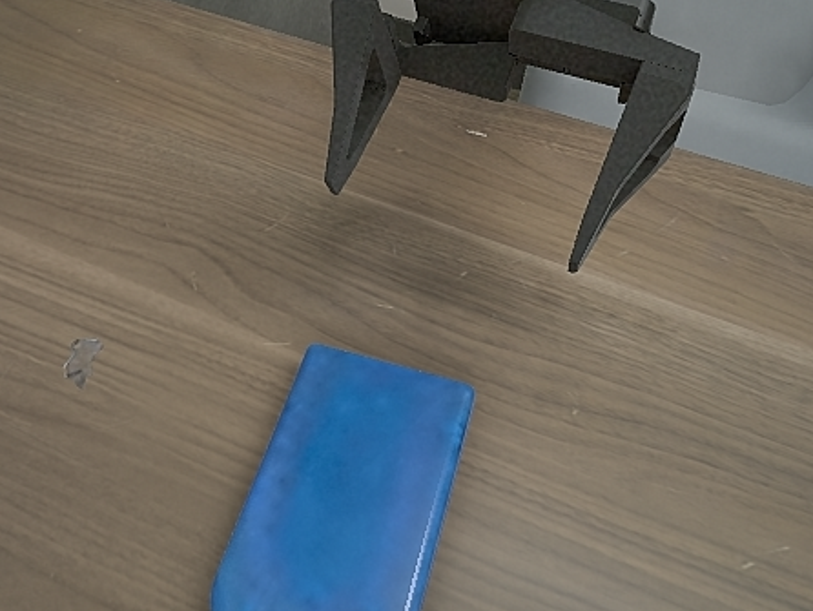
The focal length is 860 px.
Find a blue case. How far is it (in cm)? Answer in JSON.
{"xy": [345, 440], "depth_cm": 38.5}
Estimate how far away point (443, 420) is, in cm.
38.9
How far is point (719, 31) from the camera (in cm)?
71.9
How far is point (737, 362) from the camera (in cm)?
42.7
